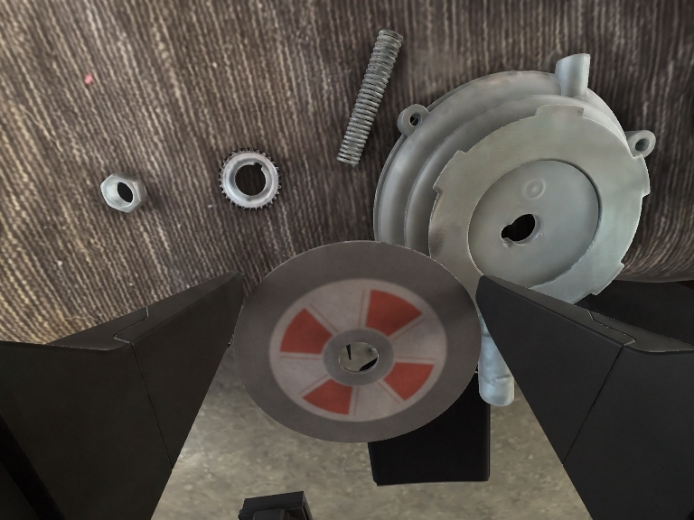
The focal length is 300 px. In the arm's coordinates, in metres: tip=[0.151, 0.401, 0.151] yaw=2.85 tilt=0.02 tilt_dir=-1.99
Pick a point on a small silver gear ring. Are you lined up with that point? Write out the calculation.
Small silver gear ring: pixel (256, 189)
Spot straight below the gripper: (349, 227)
Offset right in the picture ~ -0.054 m
Offset up in the picture ~ 0.020 m
Picture right, in the arm's axes = (cos(yaw), sin(yaw)) = (cos(2.85), sin(2.85)) = (-0.958, 0.287)
Picture up, in the arm's axes = (-sin(yaw), cos(yaw)) = (-0.287, -0.958)
Move = offset right * picture right + offset up * picture up = -0.054 * (-0.958, 0.287) + 0.020 * (-0.287, -0.958) = (0.046, -0.035) m
Target = tip + move = (0.151, 0.401) + (0.046, -0.035) = (0.197, 0.366) m
Distance to move = sqrt(0.046**2 + (-0.035)**2) = 0.058 m
Lined up (within 0.02 m)? 0.058 >= 0.02, so no
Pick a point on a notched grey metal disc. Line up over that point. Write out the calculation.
Notched grey metal disc: pixel (572, 129)
Spot straight below the gripper: (349, 227)
Offset right in the picture ~ 0.093 m
Offset up in the picture ~ 0.056 m
Picture right, in the arm's axes = (cos(yaw), sin(yaw)) = (cos(2.85), sin(2.85)) = (-0.958, 0.287)
Picture up, in the arm's axes = (-sin(yaw), cos(yaw)) = (-0.287, -0.958)
Move = offset right * picture right + offset up * picture up = 0.093 * (-0.958, 0.287) + 0.056 * (-0.287, -0.958) = (-0.105, -0.027) m
Target = tip + move = (0.151, 0.401) + (-0.105, -0.027) = (0.046, 0.374) m
Distance to move = sqrt((-0.105)**2 + (-0.027)**2) = 0.108 m
Lined up before moving (within 0.02 m)? 0.108 >= 0.02, so no
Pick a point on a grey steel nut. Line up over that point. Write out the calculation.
Grey steel nut: pixel (127, 198)
Spot straight below the gripper: (349, 227)
Offset right in the picture ~ -0.128 m
Offset up in the picture ~ 0.014 m
Picture right, in the arm's axes = (cos(yaw), sin(yaw)) = (cos(2.85), sin(2.85)) = (-0.958, 0.287)
Picture up, in the arm's axes = (-sin(yaw), cos(yaw)) = (-0.287, -0.958)
Move = offset right * picture right + offset up * picture up = -0.128 * (-0.958, 0.287) + 0.014 * (-0.287, -0.958) = (0.119, -0.050) m
Target = tip + move = (0.151, 0.401) + (0.119, -0.050) = (0.270, 0.351) m
Distance to move = sqrt(0.119**2 + (-0.050)**2) = 0.129 m
Lined up before moving (within 0.02 m)? 0.129 >= 0.02, so no
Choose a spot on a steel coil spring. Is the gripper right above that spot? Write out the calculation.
Steel coil spring: pixel (389, 45)
Spot straight below the gripper: (349, 227)
Offset right in the picture ~ 0.016 m
Offset up in the picture ~ 0.090 m
Picture right, in the arm's axes = (cos(yaw), sin(yaw)) = (cos(2.85), sin(2.85)) = (-0.958, 0.287)
Picture up, in the arm's axes = (-sin(yaw), cos(yaw)) = (-0.287, -0.958)
Move = offset right * picture right + offset up * picture up = 0.016 * (-0.958, 0.287) + 0.090 * (-0.287, -0.958) = (-0.041, -0.082) m
Target = tip + move = (0.151, 0.401) + (-0.041, -0.082) = (0.110, 0.319) m
Distance to move = sqrt((-0.041)**2 + (-0.082)**2) = 0.092 m
Lined up (within 0.02 m)? 0.092 >= 0.02, so no
